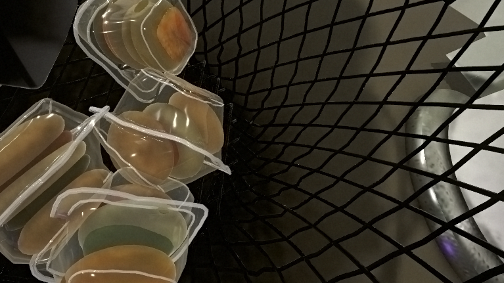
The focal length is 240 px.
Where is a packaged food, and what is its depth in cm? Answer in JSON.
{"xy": [144, 138], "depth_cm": 6.6}
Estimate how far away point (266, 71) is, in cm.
14.4
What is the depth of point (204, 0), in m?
0.105
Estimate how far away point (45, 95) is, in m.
0.090
